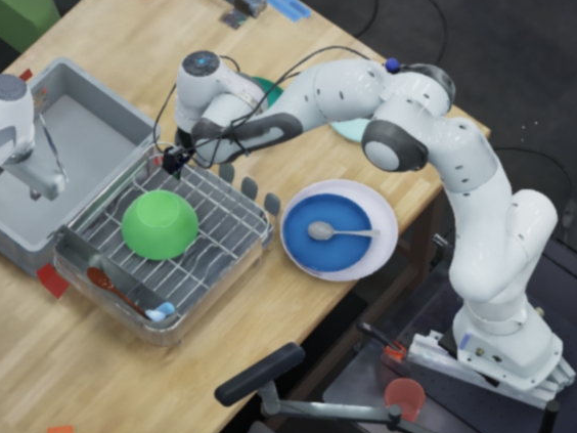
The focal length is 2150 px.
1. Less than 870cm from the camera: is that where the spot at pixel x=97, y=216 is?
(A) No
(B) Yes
B
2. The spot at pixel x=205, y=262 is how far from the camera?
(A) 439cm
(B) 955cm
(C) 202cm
A
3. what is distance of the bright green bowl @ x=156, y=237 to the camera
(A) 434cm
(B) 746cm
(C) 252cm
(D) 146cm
A
